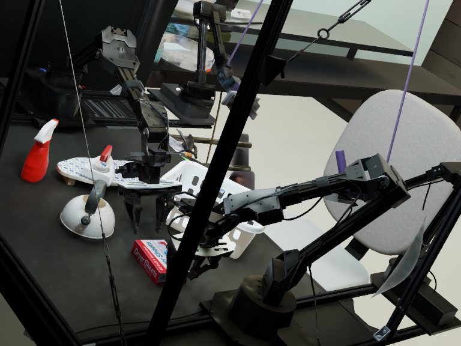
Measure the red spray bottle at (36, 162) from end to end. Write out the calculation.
Actual span ≈ 8.5 cm
Opposite edges: (30, 181), (41, 148)
Apparent span = √((41 - 30)² + (181 - 148)²) = 35 px
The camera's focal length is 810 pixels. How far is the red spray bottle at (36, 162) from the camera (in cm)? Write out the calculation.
Distance = focal length · actual span / apparent span = 810 · 8.5 / 35 = 196.7 cm
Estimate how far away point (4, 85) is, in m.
2.30
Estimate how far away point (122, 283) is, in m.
1.69
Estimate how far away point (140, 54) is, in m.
2.60
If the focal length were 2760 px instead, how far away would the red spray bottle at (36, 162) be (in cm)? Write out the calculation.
Distance = focal length · actual span / apparent span = 2760 · 8.5 / 35 = 670.3 cm
